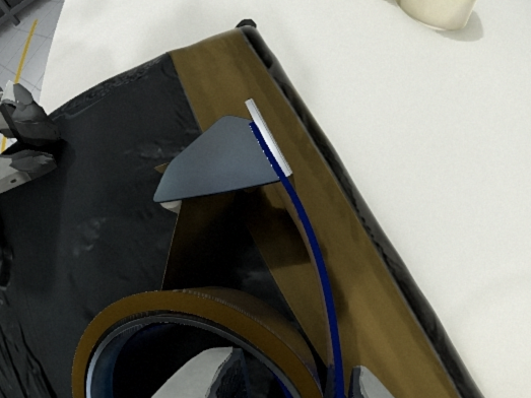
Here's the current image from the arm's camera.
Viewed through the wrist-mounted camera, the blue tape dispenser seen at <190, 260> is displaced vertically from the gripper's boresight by 4 centimeters up.
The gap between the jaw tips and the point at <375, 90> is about 20 centimeters.
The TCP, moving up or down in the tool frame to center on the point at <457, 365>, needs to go 3 centimeters down.
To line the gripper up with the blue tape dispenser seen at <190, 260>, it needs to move 4 centimeters left.
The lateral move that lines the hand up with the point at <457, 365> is 8 centimeters right.
